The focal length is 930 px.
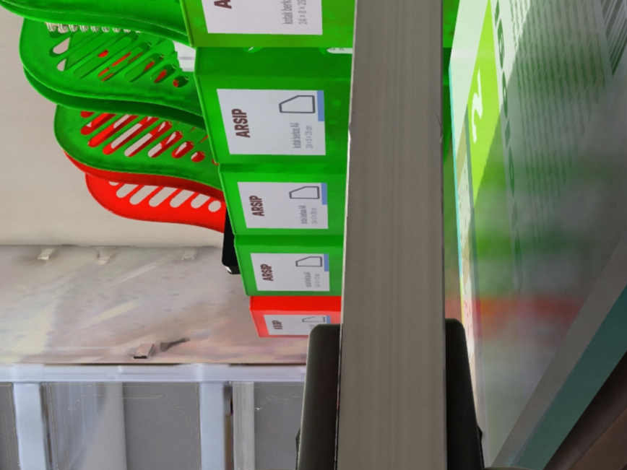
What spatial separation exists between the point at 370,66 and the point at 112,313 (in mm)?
889

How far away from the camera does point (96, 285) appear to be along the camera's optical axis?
106.2 cm

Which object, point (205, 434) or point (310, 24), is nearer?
point (310, 24)

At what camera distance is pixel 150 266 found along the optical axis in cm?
111.8

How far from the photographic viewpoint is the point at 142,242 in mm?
1181

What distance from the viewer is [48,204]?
1.10m

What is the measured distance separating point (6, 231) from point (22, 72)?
342 millimetres

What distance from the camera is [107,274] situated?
1.09 metres

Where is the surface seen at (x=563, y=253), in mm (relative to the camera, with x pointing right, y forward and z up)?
(47, 171, -3)

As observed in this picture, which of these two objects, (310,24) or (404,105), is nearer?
(404,105)

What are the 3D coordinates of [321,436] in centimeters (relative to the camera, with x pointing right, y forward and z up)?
(0.1, 11.7, -2.5)

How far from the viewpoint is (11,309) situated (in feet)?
3.28

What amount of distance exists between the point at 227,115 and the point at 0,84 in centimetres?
49.4

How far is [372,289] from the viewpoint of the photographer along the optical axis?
0.12 metres

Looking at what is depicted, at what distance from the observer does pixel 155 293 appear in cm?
103.8

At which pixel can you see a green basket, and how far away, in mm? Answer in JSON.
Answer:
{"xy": [34, 27], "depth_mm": 684}

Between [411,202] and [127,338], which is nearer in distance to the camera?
[411,202]

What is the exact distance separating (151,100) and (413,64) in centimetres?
54.0
